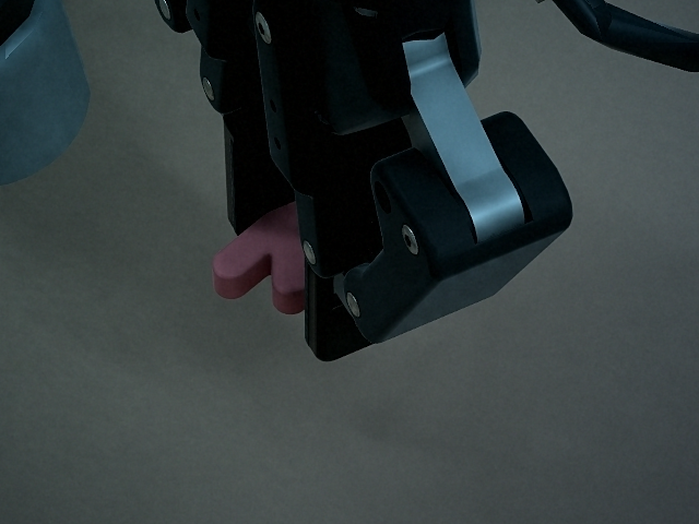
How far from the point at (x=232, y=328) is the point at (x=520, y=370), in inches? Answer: 2.6 inches
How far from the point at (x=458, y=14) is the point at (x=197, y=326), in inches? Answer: 6.9 inches
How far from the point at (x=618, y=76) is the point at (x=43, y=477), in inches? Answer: 6.9 inches
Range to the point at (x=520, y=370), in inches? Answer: 21.6 inches
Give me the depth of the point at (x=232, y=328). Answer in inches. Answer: 21.8 inches
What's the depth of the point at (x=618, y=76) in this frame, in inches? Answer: 23.5 inches
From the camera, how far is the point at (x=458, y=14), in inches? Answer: 15.7 inches
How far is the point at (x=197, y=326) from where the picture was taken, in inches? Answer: 21.8 inches
